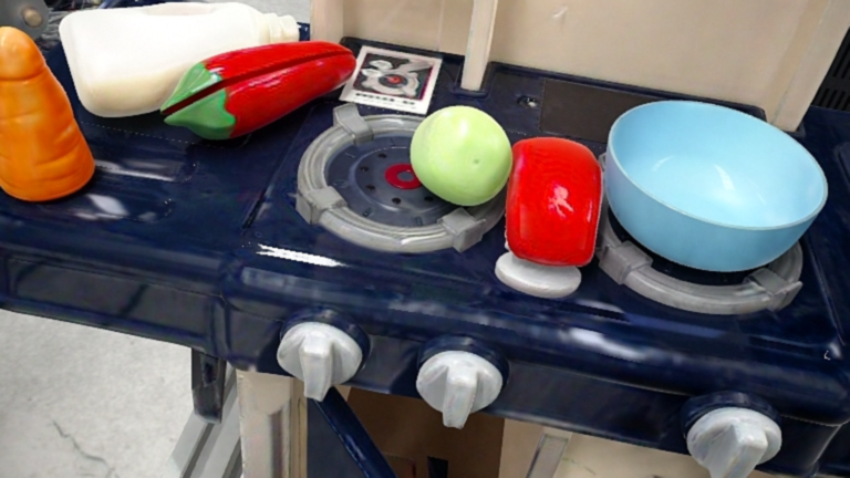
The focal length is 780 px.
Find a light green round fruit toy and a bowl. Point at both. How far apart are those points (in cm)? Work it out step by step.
Light green round fruit toy: pixel (455, 153), depth ≈ 25.1 cm
Bowl: pixel (711, 209), depth ≈ 28.7 cm
Offset across the image ≈ 9.7 cm
Depth offset = 28.7 - 25.1 = 3.6 cm
Straight-line distance = sqrt(offset across the image^2 + depth offset^2) = sqrt(9.7^2 + 3.6^2) = 10.3 cm
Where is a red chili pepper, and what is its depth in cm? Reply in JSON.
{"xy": [257, 105], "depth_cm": 29.0}
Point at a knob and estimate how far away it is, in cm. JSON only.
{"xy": [733, 449], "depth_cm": 23.4}
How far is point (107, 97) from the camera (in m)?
0.292
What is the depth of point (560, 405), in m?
0.262
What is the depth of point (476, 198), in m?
0.261
